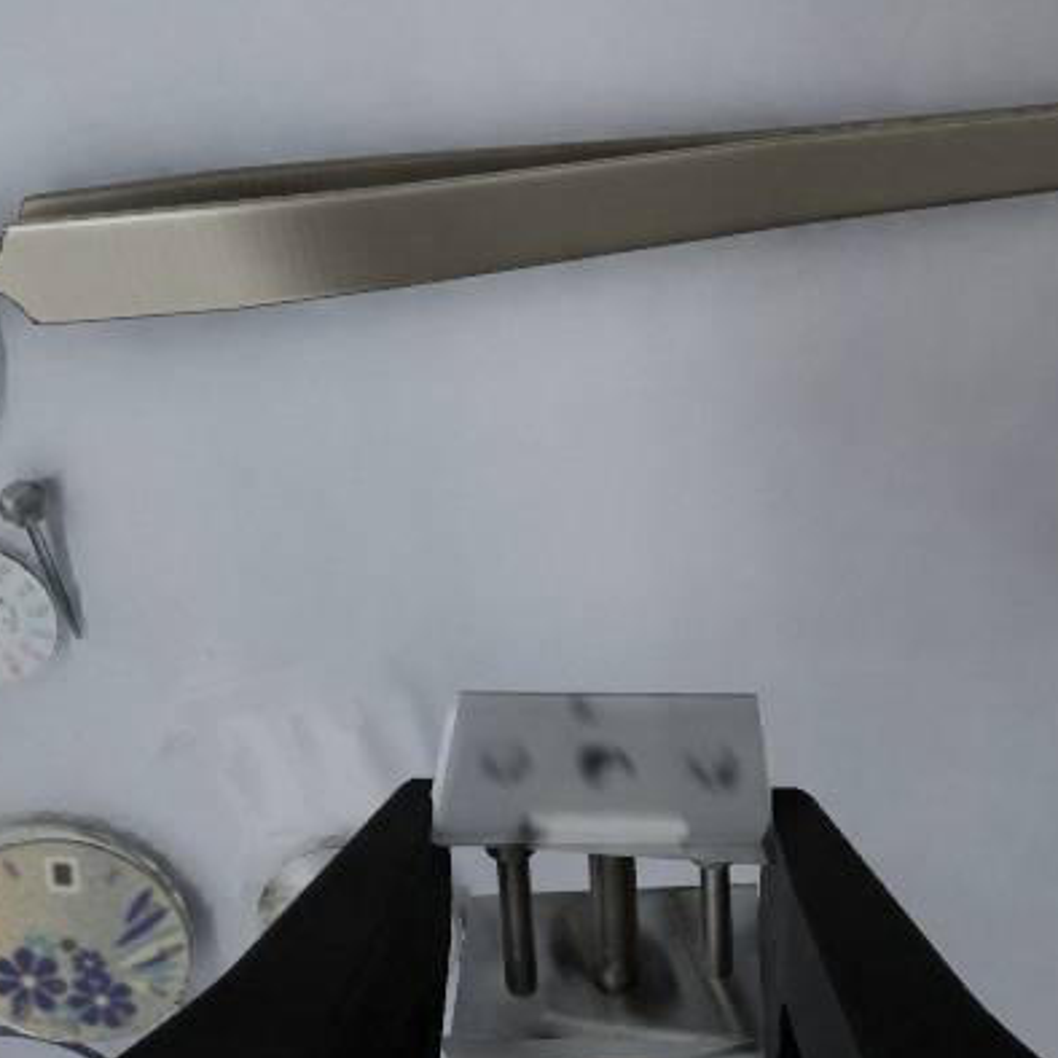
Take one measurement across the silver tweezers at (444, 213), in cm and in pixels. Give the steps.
Physical size ≈ 1.2 cm
Edge pixels: (437, 150), (453, 279)
Apparent size = √((453 - 437)² + (279 - 150)²) = 130 px
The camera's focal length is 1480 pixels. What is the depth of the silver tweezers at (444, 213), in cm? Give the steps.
Distance from the camera = focal length × physical size / apparent size = 1480 × 1.2 / 130 = 13.7 cm
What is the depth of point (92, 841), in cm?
16.5
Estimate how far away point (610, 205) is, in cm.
12.9
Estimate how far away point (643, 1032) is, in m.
0.109
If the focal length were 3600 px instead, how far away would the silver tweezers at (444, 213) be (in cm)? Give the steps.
Distance from the camera = focal length × physical size / apparent size = 3600 × 1.2 / 130 = 33.2 cm
